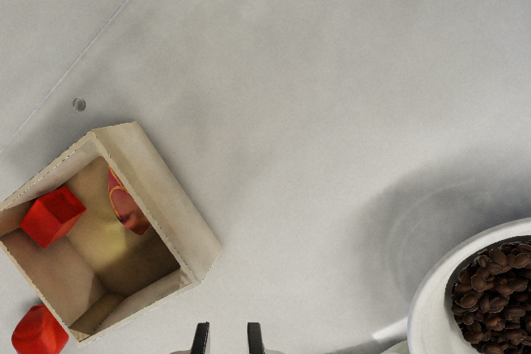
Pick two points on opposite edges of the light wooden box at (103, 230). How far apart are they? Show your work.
Physical size ≈ 13.1 cm
Opposite edges: (51, 162), (161, 305)
Apparent size = √((161 − 51)² + (305 − 162)²) = 180 px
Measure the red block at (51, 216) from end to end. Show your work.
Physical size ≈ 5.0 cm
Opposite edges: (31, 237), (73, 194)
Apparent size = √((73 − 31)² + (237 − 194)²) = 60 px
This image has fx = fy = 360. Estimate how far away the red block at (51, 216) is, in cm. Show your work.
Distance from the camera = focal length × physical size ÷ apparent size = 360 × 5.0 ÷ 60 = 30.0 cm
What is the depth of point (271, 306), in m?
0.323
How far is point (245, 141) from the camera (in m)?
0.288
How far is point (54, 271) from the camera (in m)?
0.317
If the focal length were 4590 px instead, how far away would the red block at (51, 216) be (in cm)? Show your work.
Distance from the camera = focal length × physical size ÷ apparent size = 4590 × 5.0 ÷ 60 = 382.5 cm
